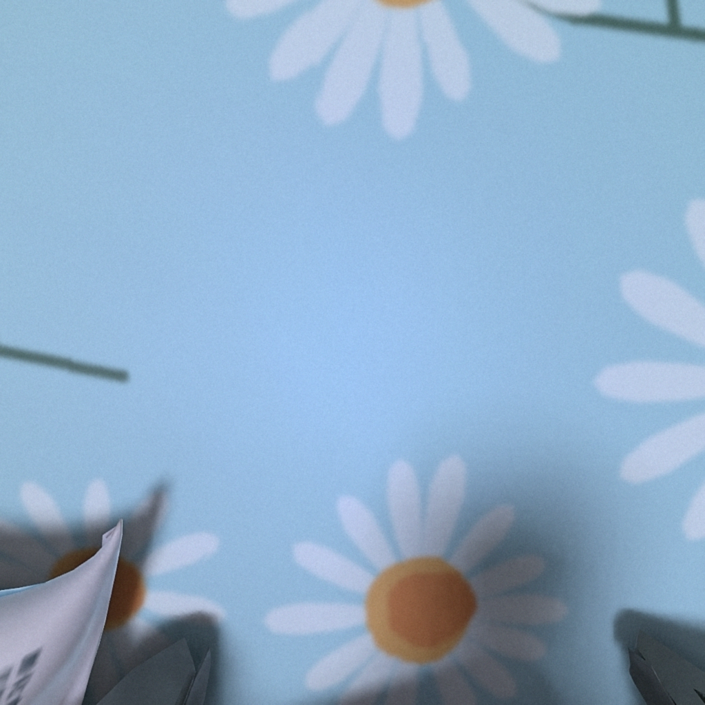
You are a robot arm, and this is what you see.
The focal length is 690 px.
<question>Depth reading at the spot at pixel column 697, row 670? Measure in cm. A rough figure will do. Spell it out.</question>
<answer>eleven centimetres</answer>
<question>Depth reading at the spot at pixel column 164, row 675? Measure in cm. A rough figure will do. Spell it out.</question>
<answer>eleven centimetres</answer>
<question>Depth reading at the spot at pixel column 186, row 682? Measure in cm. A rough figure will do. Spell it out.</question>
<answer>eleven centimetres</answer>
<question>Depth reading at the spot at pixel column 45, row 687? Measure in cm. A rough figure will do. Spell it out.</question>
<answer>ten centimetres</answer>
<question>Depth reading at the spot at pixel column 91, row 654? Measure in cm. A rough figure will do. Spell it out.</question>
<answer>eleven centimetres</answer>
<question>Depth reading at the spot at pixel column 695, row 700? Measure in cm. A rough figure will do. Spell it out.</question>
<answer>eleven centimetres</answer>
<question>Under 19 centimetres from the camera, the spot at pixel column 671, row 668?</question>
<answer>yes</answer>
